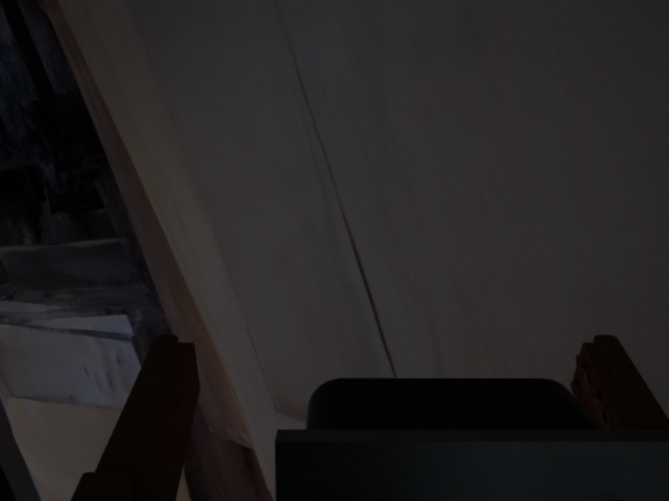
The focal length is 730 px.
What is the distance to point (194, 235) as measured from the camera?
57.2 cm

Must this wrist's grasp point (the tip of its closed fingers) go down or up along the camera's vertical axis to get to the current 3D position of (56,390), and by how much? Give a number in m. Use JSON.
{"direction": "down", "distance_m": 0.279}

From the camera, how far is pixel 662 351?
24.5 centimetres

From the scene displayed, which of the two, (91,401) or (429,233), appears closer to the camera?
(429,233)

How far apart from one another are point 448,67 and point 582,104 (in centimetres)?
5.9

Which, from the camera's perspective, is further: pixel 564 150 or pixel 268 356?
pixel 268 356

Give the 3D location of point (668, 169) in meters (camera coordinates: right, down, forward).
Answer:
(0.100, -0.024, 0.219)

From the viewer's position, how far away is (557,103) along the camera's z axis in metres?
0.242

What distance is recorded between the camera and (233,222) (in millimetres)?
487

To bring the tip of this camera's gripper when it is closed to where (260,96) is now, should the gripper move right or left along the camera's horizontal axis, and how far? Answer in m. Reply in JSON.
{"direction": "left", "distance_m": 0.050}

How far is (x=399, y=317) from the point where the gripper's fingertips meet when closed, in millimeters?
235

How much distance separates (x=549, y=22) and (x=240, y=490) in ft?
3.592

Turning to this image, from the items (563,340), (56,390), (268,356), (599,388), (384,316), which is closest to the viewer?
(599,388)

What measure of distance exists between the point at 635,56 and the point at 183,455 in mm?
172

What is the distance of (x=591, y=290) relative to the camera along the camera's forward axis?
260mm

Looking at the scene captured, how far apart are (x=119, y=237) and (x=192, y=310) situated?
277 millimetres

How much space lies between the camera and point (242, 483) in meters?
1.200

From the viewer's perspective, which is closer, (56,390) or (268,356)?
(268,356)

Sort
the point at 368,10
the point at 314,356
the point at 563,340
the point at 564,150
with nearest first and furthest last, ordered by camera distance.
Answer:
the point at 564,150, the point at 563,340, the point at 368,10, the point at 314,356

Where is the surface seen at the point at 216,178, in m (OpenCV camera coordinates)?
(-0.078, -0.048, 0.484)

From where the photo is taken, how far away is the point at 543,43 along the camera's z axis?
23.7 cm

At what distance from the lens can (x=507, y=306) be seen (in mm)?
299

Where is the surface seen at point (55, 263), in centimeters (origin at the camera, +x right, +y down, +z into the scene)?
(-66.2, 3.0, 172.8)

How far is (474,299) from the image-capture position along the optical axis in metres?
0.316

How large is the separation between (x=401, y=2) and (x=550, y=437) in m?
0.258

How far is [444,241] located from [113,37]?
34.4 centimetres

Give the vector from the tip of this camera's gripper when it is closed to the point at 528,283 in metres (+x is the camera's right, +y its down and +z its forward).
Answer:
(0.066, -0.009, 0.144)
